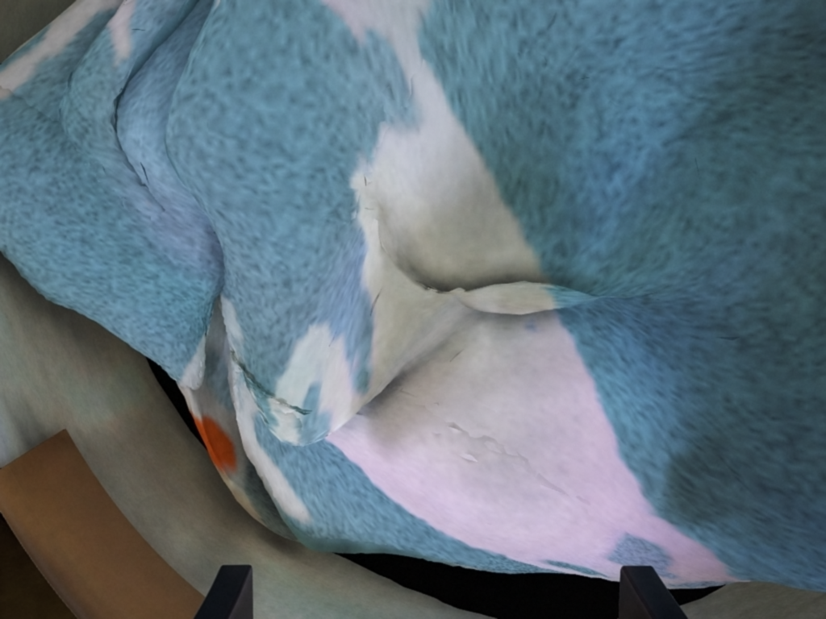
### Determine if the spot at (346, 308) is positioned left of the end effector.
Yes.

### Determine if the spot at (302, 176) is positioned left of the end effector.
Yes.

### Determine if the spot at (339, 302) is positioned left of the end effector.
Yes.

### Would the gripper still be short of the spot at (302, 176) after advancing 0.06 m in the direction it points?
No.

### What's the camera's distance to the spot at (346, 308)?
0.220 m.

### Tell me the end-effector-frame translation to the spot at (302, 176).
Left by 0.039 m / up by 0.105 m / forward by 0.048 m.

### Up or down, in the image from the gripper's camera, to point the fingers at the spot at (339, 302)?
Up.

